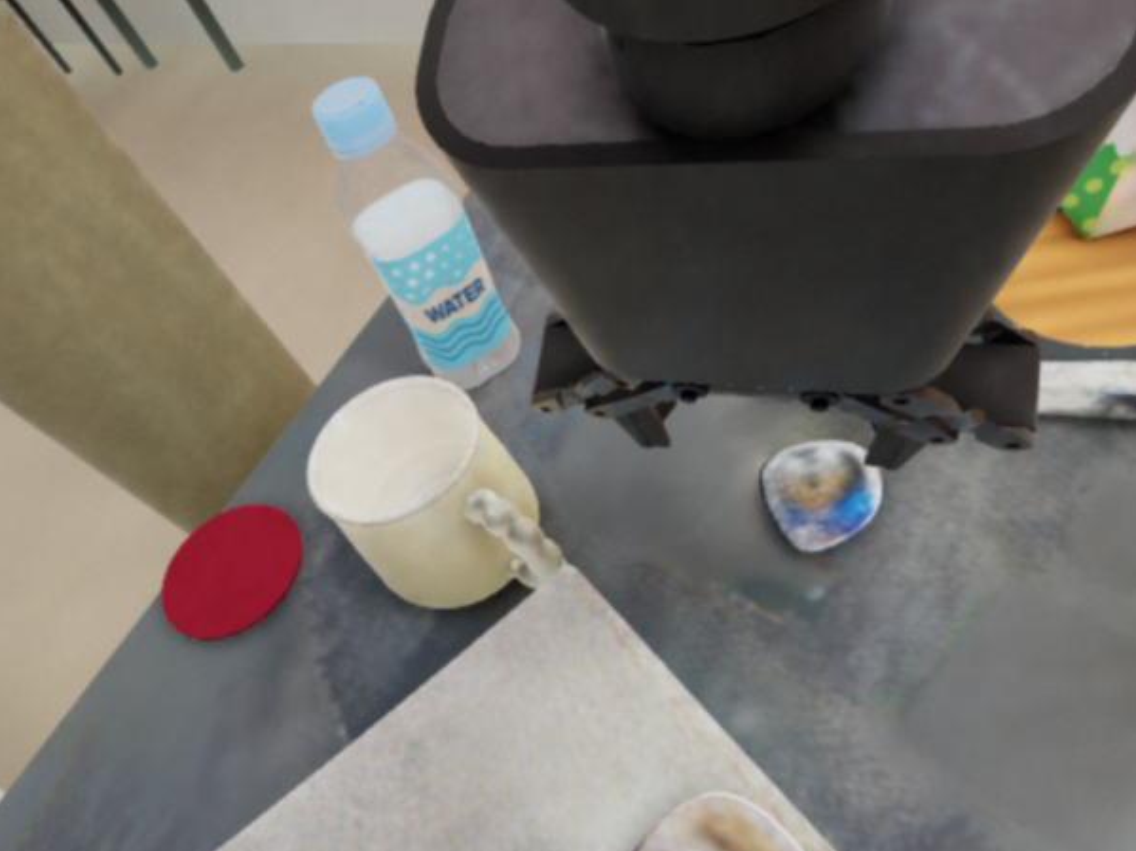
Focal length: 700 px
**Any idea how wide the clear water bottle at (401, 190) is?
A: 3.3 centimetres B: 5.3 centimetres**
B

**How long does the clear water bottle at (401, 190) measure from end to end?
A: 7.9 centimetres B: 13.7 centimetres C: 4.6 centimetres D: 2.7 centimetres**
B

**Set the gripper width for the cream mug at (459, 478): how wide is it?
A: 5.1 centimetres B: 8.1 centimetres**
B

